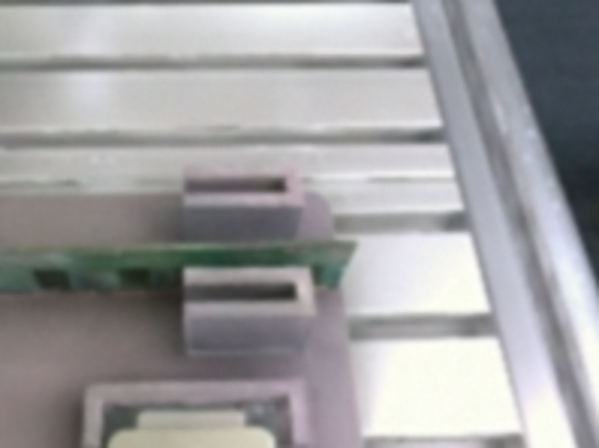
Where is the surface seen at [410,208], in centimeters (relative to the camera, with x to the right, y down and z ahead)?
(3.6, -0.3, 23.0)

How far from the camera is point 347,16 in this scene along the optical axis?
286 millimetres

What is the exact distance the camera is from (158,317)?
18.4cm

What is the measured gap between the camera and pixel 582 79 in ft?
5.155

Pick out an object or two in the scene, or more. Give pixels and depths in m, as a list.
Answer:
- green ram stick [136,266]: 0.171 m

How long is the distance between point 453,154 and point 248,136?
0.078 meters

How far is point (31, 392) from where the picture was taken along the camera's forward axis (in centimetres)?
16.5

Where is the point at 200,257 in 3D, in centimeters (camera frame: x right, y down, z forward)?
(-2.9, 1.0, 17.0)

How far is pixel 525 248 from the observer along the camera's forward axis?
242 millimetres

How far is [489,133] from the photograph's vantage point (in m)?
0.273

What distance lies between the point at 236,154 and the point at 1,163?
3.39 inches

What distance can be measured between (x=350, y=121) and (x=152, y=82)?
80mm

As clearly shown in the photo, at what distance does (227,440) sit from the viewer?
150 mm

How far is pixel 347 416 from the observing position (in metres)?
0.175
